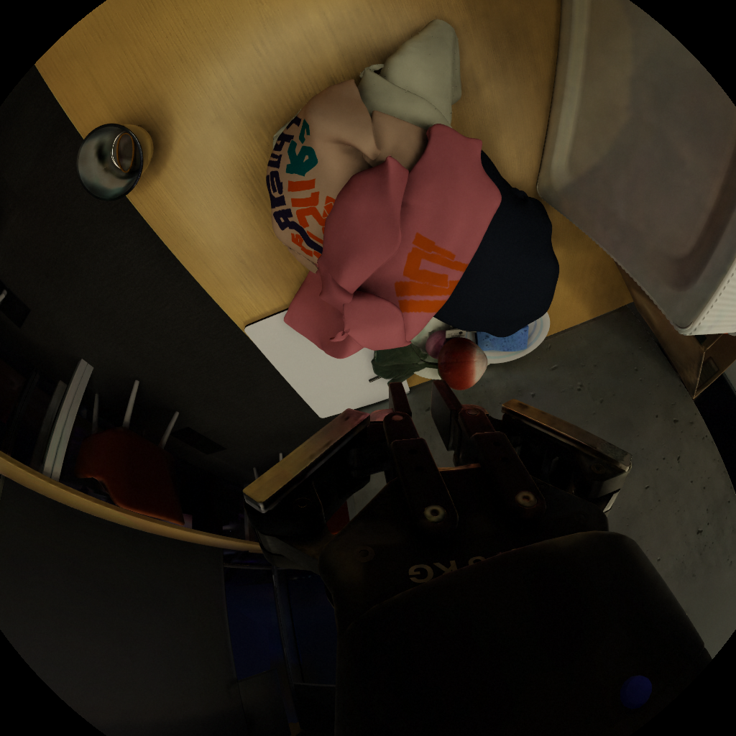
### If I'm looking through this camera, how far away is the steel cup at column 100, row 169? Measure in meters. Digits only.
0.188

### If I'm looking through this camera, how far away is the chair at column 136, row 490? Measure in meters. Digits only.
1.119

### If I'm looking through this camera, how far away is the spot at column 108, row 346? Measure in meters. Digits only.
1.236

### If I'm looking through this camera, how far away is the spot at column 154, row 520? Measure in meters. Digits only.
1.371

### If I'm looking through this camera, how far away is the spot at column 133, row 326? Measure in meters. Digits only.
1.196

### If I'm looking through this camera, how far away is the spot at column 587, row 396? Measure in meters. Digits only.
0.489

